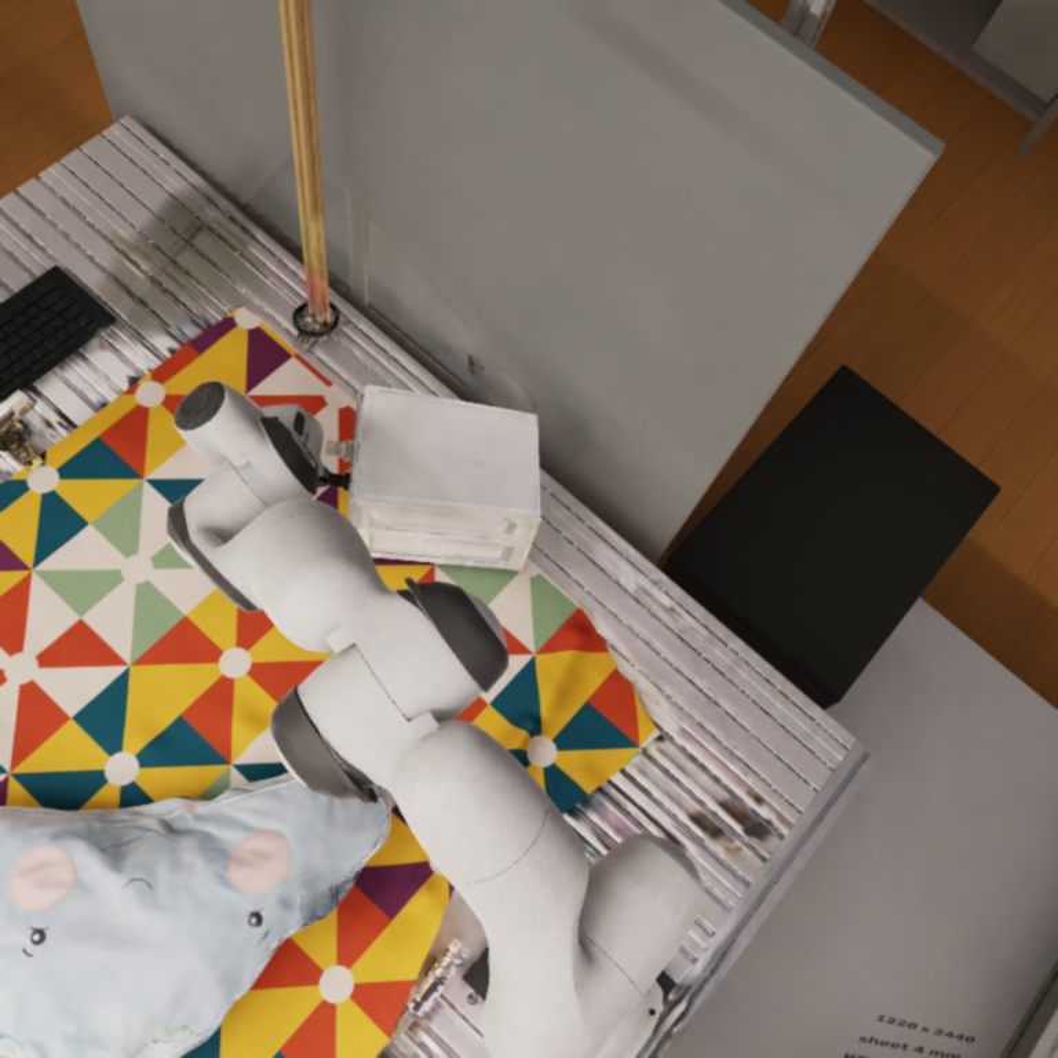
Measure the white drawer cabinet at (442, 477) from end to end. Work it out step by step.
True size ~ 24.2 cm
Opposite edges: (350, 469), (539, 486)
Size in pixels = sqrt((539 - 350)**2 + (486 - 469)**2) = 190 px
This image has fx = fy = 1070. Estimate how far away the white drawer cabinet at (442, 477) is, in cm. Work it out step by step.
Distance from the camera = focal length * true size / size in pixels = 1070 * 24.2 / 190 = 136.3 cm
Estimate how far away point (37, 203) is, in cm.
164.9
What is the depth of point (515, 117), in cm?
111.7
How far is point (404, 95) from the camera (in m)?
1.222
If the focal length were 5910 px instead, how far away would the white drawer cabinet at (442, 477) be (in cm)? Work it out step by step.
Distance from the camera = focal length * true size / size in pixels = 5910 * 24.2 / 190 = 752.7 cm
